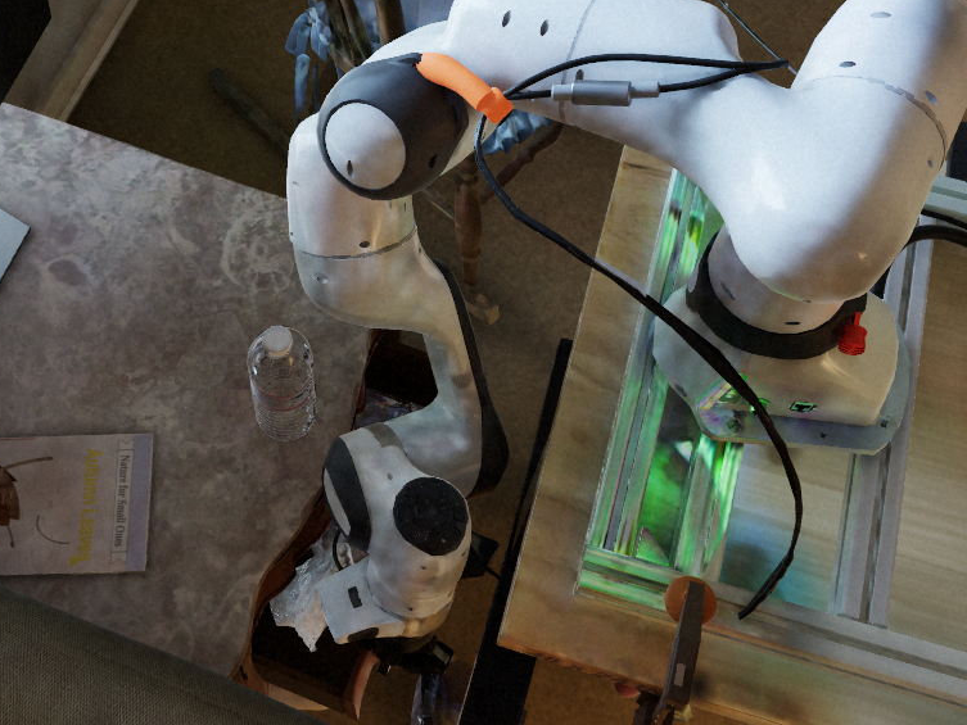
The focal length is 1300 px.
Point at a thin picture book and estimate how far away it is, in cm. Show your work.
Position in the image: (60, 526)
Endpoints: (34, 436), (39, 574)
Size in pixels = √((39 - 34)² + (574 - 436)²) = 138 px
Actual size ≈ 14.9 cm
Depth = focal length × actual size / size in pixels = 1300 × 14.9 / 138 = 140.4 cm
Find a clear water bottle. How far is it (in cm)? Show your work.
Position in the image: (287, 385)
Endpoints: (251, 388), (313, 378)
Size in pixels = √((313 - 251)² + (388 - 378)²) = 63 px
Actual size ≈ 6.1 cm
Depth = focal length × actual size / size in pixels = 1300 × 6.1 / 63 = 125.9 cm
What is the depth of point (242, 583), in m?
1.305
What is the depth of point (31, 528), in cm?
132.9
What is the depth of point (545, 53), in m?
0.910
